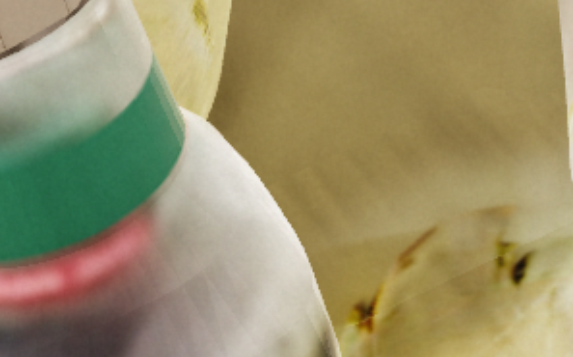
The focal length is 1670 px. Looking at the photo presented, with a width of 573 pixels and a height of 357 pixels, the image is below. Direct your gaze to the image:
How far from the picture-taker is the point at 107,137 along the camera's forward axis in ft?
0.671

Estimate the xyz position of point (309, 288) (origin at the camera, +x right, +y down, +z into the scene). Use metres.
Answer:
(0.003, 0.015, 0.226)

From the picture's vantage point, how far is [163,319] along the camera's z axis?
0.701 feet

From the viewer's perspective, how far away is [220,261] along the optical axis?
0.710 ft

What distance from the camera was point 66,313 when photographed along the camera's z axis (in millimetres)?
210

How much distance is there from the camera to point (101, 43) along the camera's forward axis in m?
0.200

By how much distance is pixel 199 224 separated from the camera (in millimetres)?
216

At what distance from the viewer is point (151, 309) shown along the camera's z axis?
0.698 ft

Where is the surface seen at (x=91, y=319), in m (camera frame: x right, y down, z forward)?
(-0.025, 0.018, 0.211)

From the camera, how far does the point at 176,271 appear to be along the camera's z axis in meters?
0.213

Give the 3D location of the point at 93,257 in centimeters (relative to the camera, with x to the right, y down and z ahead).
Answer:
(-2.4, 1.0, 21.0)

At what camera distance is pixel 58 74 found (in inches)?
7.73
